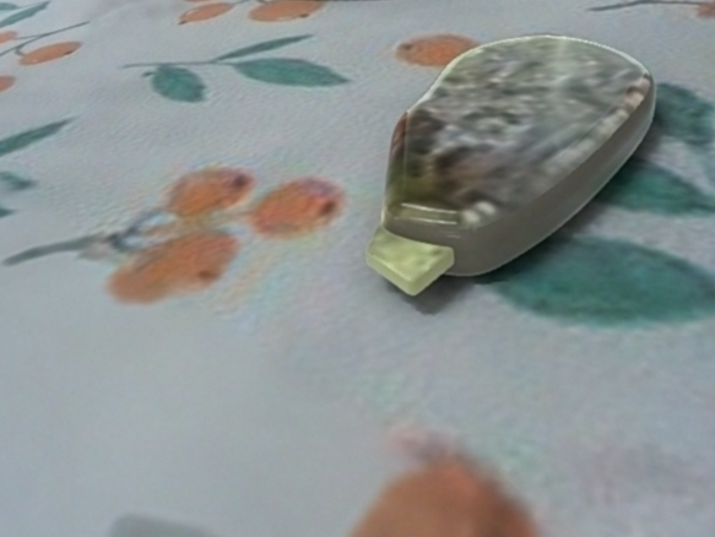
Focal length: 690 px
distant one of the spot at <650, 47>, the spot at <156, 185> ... the spot at <650, 47>
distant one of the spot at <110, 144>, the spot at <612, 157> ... the spot at <110, 144>
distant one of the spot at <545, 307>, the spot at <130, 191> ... the spot at <130, 191>
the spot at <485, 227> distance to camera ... 10.1 cm
